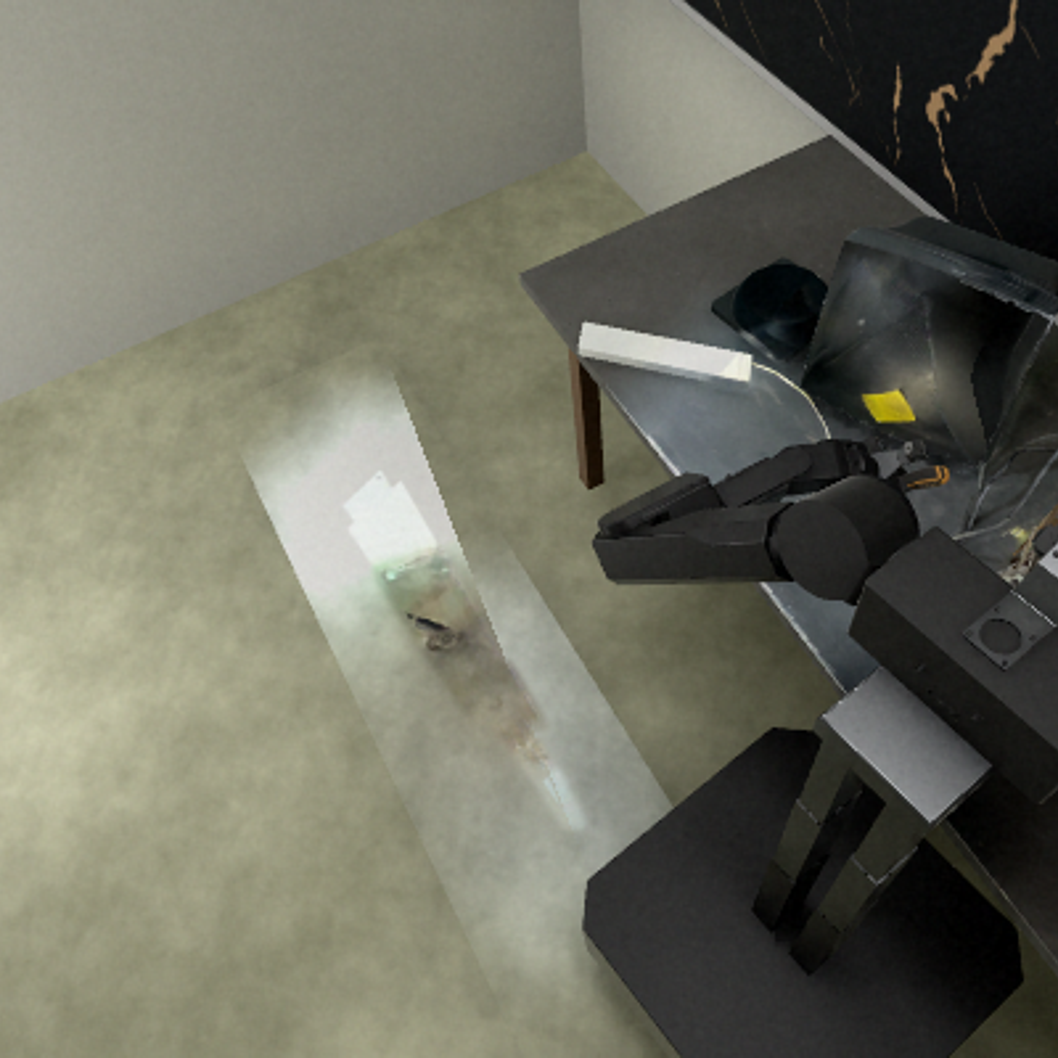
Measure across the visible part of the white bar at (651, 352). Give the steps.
Physical size: about 33.1 cm
Edge pixels: (579, 338), (750, 372)
Size in pixels = sqrt((750 - 579)^2 + (372 - 338)^2) = 174 px
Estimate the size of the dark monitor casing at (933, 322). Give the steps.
Physical size: about 37.8 cm
Edge pixels: (892, 435), (968, 230)
Size in pixels = sqrt((968 - 892)^2 + (435 - 230)^2) = 219 px
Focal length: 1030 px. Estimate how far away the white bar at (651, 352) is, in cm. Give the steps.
Distance from the camera = focal length * physical size / size in pixels = 1030 * 33.1 / 174 = 195.9 cm
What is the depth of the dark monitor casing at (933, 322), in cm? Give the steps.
Distance from the camera = focal length * physical size / size in pixels = 1030 * 37.8 / 219 = 177.8 cm
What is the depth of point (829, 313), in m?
1.788
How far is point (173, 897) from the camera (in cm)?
226.2
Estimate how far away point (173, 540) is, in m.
2.787
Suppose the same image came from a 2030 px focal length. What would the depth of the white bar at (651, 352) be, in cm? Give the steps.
Distance from the camera = focal length * physical size / size in pixels = 2030 * 33.1 / 174 = 386.2 cm
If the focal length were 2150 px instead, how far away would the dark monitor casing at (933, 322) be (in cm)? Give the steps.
Distance from the camera = focal length * physical size / size in pixels = 2150 * 37.8 / 219 = 371.1 cm
